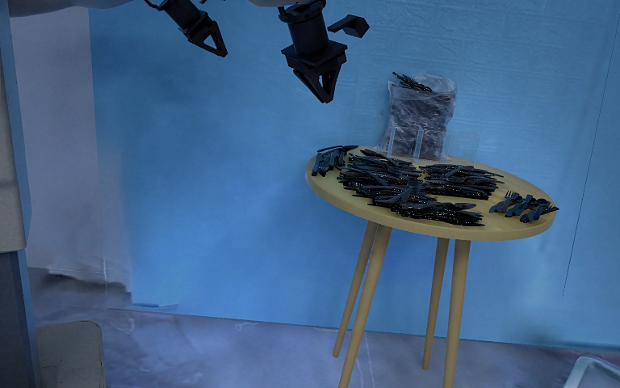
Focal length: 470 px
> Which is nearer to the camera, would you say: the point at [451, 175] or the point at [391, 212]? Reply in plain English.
In this photo, of the point at [451, 175] and the point at [391, 212], the one closer to the camera is the point at [391, 212].
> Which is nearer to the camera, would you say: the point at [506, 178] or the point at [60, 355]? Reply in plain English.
In this photo, of the point at [506, 178] and the point at [60, 355], the one closer to the camera is the point at [60, 355].
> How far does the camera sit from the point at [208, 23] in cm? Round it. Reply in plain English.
In camera coordinates, the point at [208, 23] has a depth of 103cm.
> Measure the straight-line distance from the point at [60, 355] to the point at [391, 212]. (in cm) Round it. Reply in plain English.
The vector from the point at [60, 355] to the point at [391, 212] has a length of 83cm.
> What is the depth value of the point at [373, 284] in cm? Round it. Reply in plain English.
The range from the camera to the point at [373, 284] is 114cm.
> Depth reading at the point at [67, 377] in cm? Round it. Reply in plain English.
The scene depth at the point at [67, 377] is 102cm.
